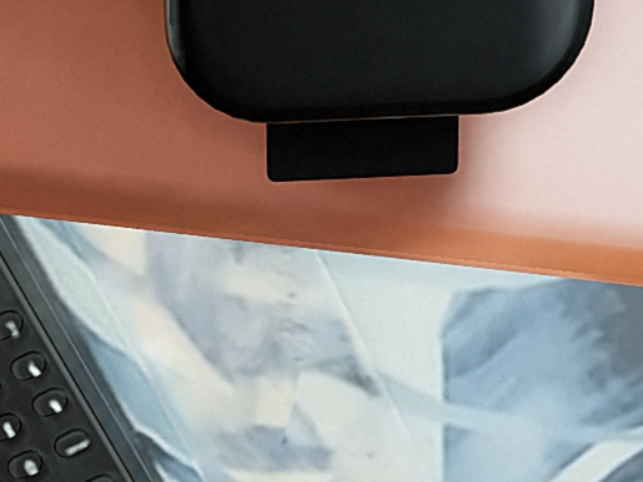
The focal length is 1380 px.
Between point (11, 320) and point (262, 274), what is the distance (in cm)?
5.7

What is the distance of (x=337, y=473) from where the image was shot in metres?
0.33

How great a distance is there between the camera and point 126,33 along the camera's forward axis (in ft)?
0.48

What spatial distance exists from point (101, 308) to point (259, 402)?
1.67 inches

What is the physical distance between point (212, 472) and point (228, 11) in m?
0.21

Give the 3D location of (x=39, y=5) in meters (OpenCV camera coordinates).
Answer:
(-0.030, -0.025, 0.145)

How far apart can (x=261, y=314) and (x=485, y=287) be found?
0.168 feet

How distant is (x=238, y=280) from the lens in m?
0.31

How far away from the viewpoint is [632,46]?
0.15 meters

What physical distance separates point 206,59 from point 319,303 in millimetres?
189

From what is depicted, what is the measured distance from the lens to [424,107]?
0.428ft

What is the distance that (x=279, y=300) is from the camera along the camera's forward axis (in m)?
0.31

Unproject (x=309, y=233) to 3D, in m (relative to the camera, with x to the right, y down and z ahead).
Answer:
(-0.001, -0.001, 0.154)

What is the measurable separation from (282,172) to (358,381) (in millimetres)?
180

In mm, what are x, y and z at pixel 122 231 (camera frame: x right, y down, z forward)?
(-44, -2, 307)

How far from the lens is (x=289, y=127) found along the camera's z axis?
0.469 feet

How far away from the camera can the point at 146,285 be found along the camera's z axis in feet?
1.02

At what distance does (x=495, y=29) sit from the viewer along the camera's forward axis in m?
0.13
